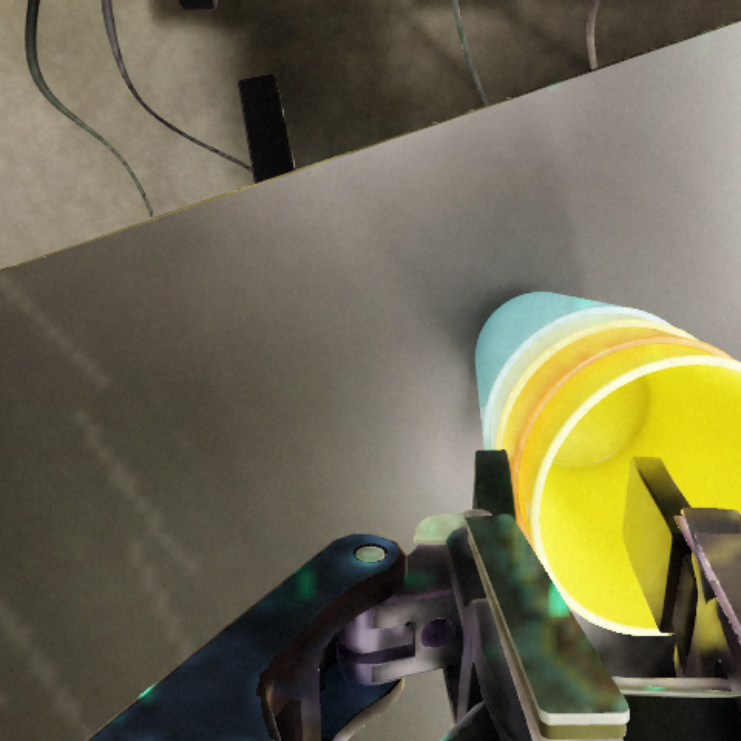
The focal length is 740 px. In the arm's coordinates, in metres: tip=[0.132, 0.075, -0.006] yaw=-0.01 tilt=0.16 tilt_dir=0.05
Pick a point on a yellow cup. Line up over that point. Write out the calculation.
Yellow cup: at (507, 388)
Going straight down, the gripper lands at: (537, 453)
Gap right in the image: about -0.001 m
Gap up in the image: about 0.008 m
Image right, in the arm's axes = (cos(yaw), sin(yaw)) = (cos(-0.01), sin(-0.01)) = (1.000, -0.010)
Image up, in the arm's axes = (-sin(yaw), cos(yaw)) = (0.010, 1.000)
Move = gap right * image right + gap up * image up = -0.001 * (1.000, -0.010) + 0.008 * (0.010, 1.000) = (-0.001, 0.008) m
New position = tip + move = (0.132, 0.075) + (-0.001, 0.008) = (0.131, 0.083) m
Length of the move = sqrt((-0.001)^2 + 0.008^2) = 0.008 m
Lined up before moving (within 0.02 m)? 0.008 < 0.02, so yes
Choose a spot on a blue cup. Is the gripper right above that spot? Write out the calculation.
Blue cup: at (505, 341)
Going straight down, the gripper lands at: (537, 453)
Gap right in the image: about 0.005 m, after correcting for the viewing angle (in raw pixels, the point is left of the landing spot)
Gap up in the image: about 0.014 m
Image right, in the arm's axes = (cos(yaw), sin(yaw)) = (cos(-0.01), sin(-0.01)) = (1.000, -0.010)
Image up, in the arm's axes = (-sin(yaw), cos(yaw)) = (0.010, 1.000)
Move = gap right * image right + gap up * image up = 0.005 * (1.000, -0.010) + 0.014 * (0.010, 1.000) = (0.005, 0.014) m
New position = tip + move = (0.132, 0.075) + (0.005, 0.014) = (0.137, 0.089) m
Length of the move = sqrt(0.005^2 + 0.014^2) = 0.015 m
Lined up (within 0.02 m)? 0.015 < 0.02, so yes
